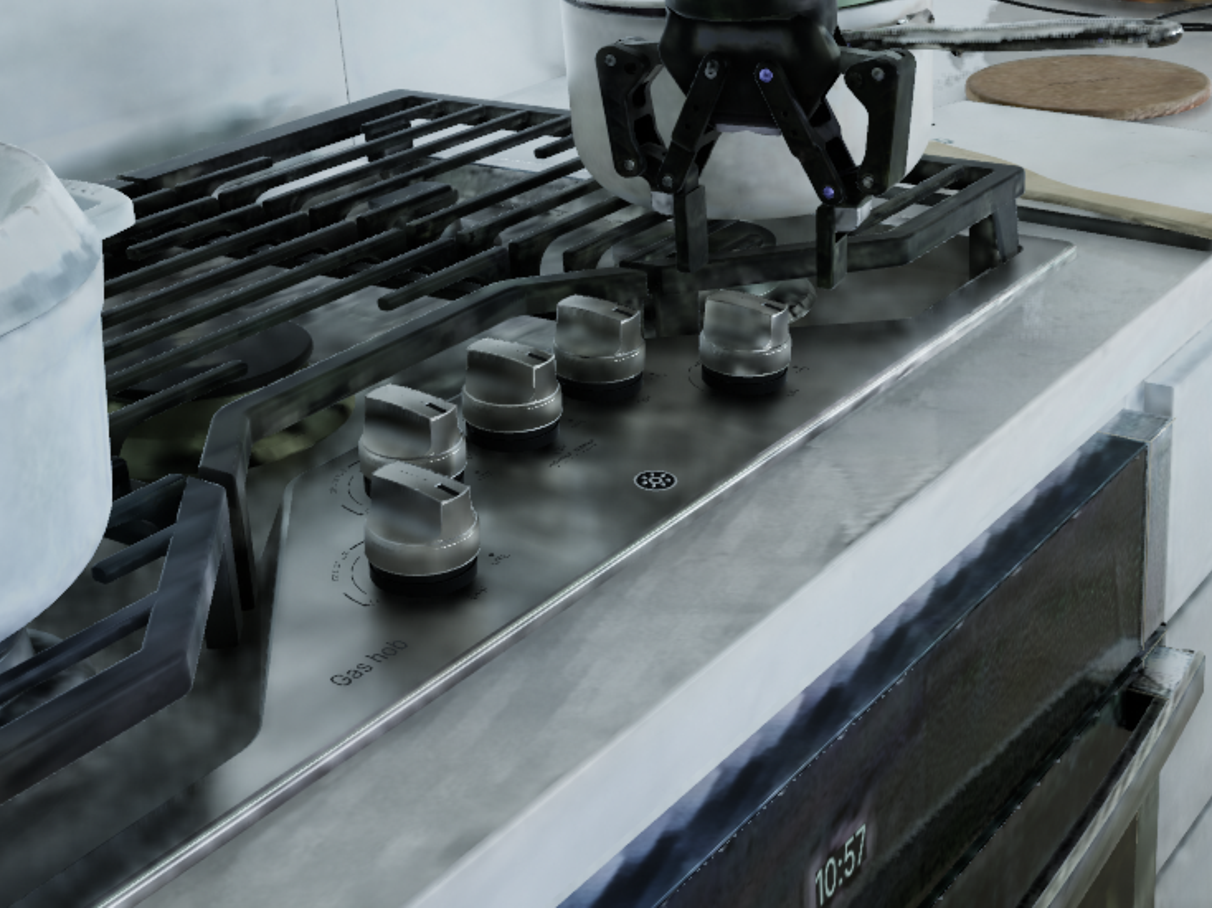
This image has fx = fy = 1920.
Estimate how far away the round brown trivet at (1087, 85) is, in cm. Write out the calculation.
Physical size ≈ 18.4 cm
Edges: (969, 77), (1211, 94)
Size in pixels = √((1211 - 969)² + (94 - 77)²) = 243 px
Depth = focal length × physical size / size in pixels = 1920 × 18.4 / 243 = 145.4 cm
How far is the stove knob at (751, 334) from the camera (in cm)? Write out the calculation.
Physical size ≈ 4.0 cm
Edges: (703, 330), (790, 338)
Size in pixels = √((790 - 703)² + (338 - 330)²) = 87 px
Depth = focal length × physical size / size in pixels = 1920 × 4.0 / 87 = 88.3 cm
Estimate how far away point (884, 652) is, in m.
0.85
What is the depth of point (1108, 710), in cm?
107.1
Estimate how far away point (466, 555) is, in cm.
70.9
